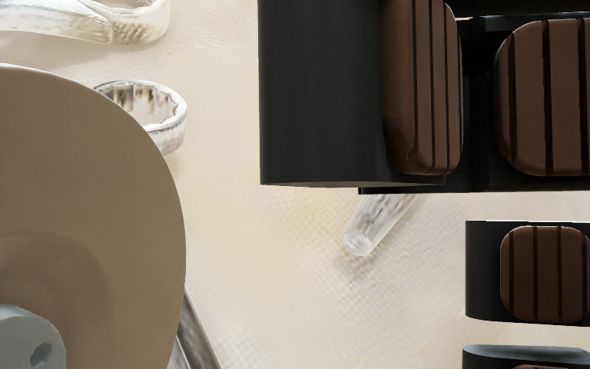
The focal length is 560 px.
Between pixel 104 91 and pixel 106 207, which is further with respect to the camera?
pixel 104 91

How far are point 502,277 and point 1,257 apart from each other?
86 millimetres

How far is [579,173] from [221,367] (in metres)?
0.10

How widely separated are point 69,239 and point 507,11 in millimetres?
73

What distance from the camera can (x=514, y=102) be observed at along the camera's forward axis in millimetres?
64

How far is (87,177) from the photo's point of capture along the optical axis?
0.09m

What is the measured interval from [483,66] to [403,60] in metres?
0.03

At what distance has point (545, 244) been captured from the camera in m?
0.10

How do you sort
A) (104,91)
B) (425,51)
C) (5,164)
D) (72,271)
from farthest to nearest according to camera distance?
(104,91), (72,271), (5,164), (425,51)

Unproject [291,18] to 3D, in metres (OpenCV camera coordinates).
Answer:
(0.000, -0.014, 0.046)

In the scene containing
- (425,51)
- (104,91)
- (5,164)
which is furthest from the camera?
(104,91)

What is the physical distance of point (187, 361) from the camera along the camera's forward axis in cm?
13.2

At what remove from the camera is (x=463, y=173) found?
68mm

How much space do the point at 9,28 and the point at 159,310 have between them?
12.5cm

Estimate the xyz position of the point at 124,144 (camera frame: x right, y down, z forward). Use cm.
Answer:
(-2.9, -0.7, 9.5)

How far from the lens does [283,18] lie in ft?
0.15

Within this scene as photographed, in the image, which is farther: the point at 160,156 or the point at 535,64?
the point at 160,156

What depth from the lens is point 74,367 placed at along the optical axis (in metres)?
0.10

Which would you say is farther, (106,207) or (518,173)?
(106,207)

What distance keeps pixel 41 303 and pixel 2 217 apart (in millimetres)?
23

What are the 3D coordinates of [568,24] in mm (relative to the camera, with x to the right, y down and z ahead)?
(30, -18, 63)

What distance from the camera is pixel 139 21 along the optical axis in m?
0.22

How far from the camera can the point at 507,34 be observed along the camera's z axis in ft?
0.22
